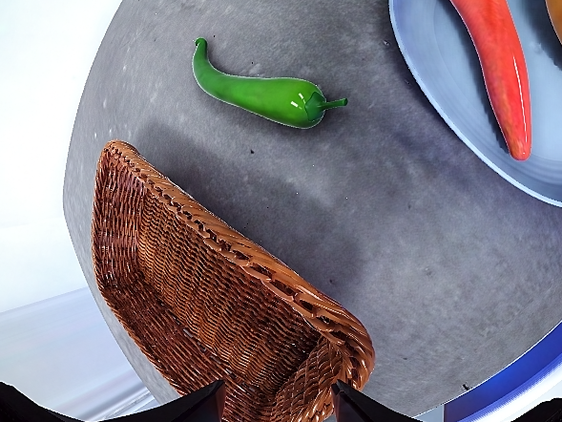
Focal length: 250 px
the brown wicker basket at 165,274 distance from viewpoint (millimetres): 244
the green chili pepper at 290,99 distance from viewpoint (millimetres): 130
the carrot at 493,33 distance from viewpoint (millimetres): 69
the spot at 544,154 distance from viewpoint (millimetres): 82
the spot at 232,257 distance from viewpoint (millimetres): 120
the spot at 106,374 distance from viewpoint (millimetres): 681
